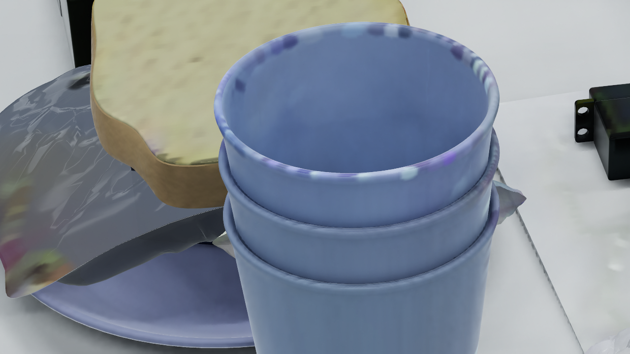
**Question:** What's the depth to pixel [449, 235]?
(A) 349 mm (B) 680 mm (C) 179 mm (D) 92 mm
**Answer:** (B) 680 mm

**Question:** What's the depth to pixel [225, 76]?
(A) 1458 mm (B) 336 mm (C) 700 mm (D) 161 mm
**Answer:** (C) 700 mm

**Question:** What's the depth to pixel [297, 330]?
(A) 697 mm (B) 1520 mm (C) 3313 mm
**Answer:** (A) 697 mm

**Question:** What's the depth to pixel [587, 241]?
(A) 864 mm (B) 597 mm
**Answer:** (A) 864 mm

